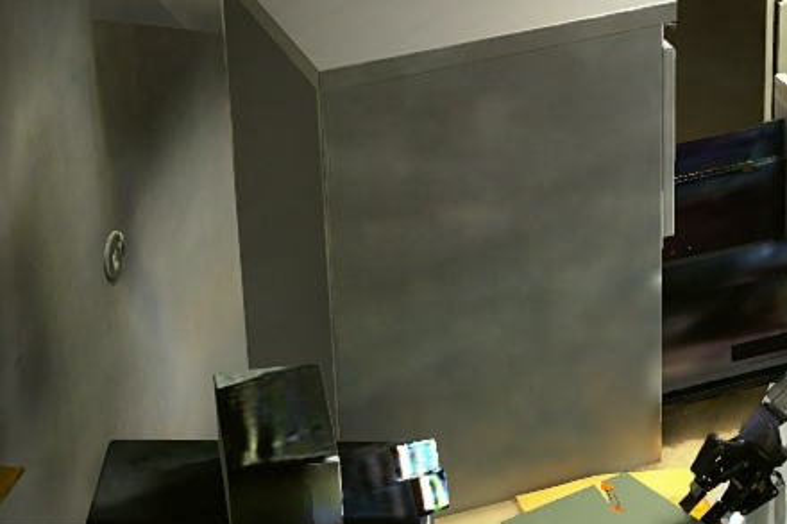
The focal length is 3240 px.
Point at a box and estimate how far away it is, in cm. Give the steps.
Location: (281, 505)
Opposite edges: (222, 465), (337, 452)
Size in pixels = √((337 − 222)² + (465 − 452)²) = 116 px
True size ≈ 13.4 cm
Distance from the camera = focal length × true size ÷ size in pixels = 3240 × 13.4 ÷ 116 = 374.3 cm
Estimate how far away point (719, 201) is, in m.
4.648
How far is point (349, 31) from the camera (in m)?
3.977
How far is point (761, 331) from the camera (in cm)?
440.9
